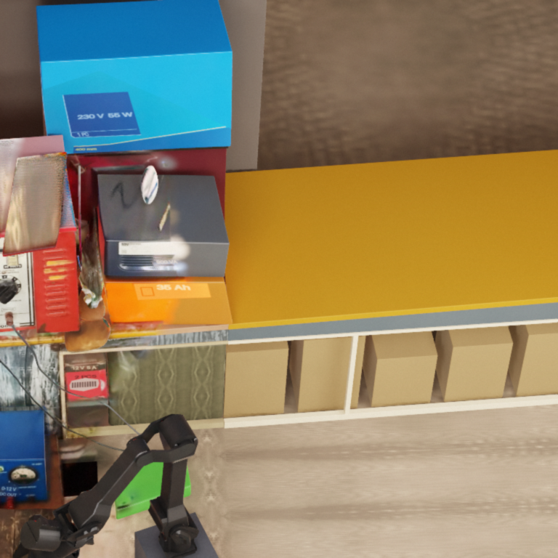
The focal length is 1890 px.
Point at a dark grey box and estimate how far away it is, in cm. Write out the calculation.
Pixel: (148, 235)
Edge pixels: (98, 220), (224, 221)
Size in the image = √((224 − 98)² + (221 − 220)²) = 126 px
Real size ≈ 28.1 cm
Depth = focal length × real size ÷ size in the image = 1890 × 28.1 ÷ 126 = 421.5 cm
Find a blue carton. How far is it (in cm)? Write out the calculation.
Pixel: (117, 52)
Edge pixels: (40, 80), (231, 71)
Size in the image = √((231 − 40)² + (80 − 71)²) = 191 px
Real size ≈ 41.5 cm
Depth = focal length × real size ÷ size in the image = 1890 × 41.5 ÷ 191 = 410.7 cm
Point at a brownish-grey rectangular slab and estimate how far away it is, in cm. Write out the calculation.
Pixel: (31, 204)
Edge pixels: (10, 201), (61, 207)
Size in the image = √((61 − 10)² + (207 − 201)²) = 51 px
Real size ≈ 11.1 cm
Depth = focal length × real size ÷ size in the image = 1890 × 11.1 ÷ 51 = 411.4 cm
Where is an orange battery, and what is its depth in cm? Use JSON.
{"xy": [182, 306], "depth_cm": 429.6}
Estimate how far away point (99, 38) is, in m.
4.129
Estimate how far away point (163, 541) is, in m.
3.970
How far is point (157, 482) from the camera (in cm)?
446.6
